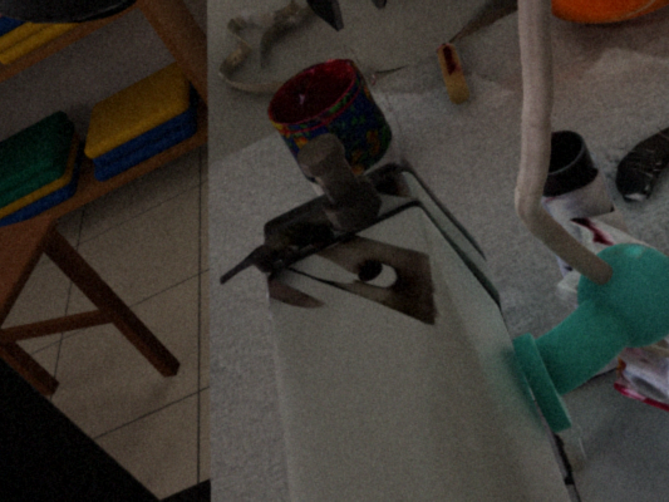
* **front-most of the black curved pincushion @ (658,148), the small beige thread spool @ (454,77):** the black curved pincushion
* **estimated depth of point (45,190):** 99 inches
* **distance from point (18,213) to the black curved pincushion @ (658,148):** 88 inches
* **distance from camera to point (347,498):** 10 inches
